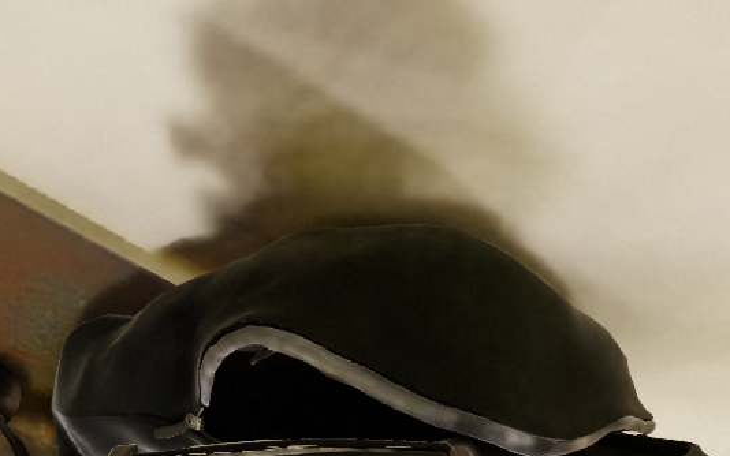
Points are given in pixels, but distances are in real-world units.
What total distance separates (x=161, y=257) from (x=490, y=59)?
43.8 centimetres

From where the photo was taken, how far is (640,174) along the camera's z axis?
342 mm

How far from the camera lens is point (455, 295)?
1.134ft

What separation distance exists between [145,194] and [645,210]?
363 mm

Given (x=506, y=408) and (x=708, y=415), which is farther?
(x=708, y=415)

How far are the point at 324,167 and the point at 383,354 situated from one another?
0.140m

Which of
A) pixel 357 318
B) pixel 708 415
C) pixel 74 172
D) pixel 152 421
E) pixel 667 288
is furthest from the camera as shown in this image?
pixel 708 415

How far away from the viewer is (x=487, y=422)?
0.979 feet

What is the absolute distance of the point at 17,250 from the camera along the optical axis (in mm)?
507

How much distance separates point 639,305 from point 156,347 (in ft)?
1.104

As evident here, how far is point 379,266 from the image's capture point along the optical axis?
1.190 feet

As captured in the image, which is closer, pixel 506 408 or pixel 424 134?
pixel 506 408

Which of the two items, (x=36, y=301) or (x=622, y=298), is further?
(x=36, y=301)

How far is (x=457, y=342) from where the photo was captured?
0.328 meters

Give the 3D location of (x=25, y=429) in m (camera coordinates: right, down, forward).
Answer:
(-0.273, 0.162, 0.492)

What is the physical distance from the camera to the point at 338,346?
1.040 feet

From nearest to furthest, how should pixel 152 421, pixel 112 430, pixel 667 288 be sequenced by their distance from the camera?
pixel 152 421, pixel 112 430, pixel 667 288

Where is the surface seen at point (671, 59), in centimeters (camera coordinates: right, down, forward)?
(12.6, -7.0, 27.1)

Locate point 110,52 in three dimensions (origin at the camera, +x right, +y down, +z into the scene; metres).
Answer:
(-0.147, -0.101, 0.348)

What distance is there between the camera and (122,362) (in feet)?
1.349

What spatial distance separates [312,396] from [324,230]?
341 mm

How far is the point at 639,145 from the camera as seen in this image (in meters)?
0.323

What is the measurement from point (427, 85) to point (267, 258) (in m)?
0.156
